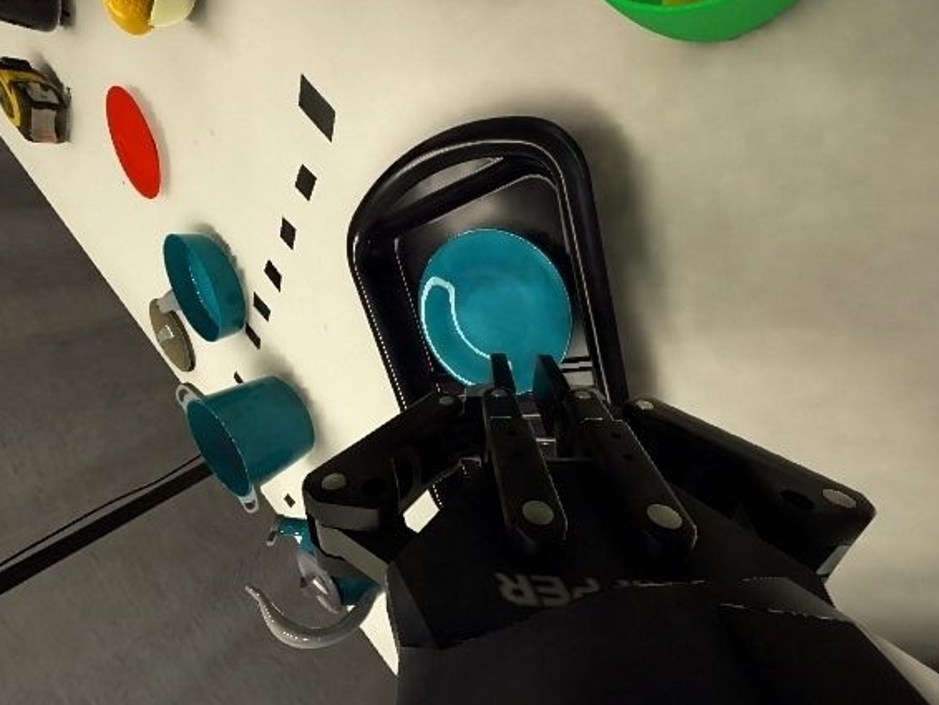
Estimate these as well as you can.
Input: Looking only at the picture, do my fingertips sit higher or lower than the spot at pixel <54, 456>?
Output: The fingertips are higher in the picture.
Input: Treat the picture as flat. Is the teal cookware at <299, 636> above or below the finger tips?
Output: The teal cookware at <299, 636> appears below the finger tips in the picture.
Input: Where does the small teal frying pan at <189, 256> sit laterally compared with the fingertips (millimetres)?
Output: Roughly 336 mm to the left.
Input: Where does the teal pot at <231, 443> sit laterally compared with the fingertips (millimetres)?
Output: Roughly 296 mm to the left.
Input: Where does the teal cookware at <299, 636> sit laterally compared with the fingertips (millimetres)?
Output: Roughly 163 mm to the left.
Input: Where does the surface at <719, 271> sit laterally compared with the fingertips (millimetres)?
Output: Roughly 82 mm to the right.
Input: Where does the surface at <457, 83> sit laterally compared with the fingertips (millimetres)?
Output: Roughly 31 mm to the left.
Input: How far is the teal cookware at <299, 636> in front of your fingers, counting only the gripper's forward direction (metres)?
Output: 0.024 m along the approach axis.
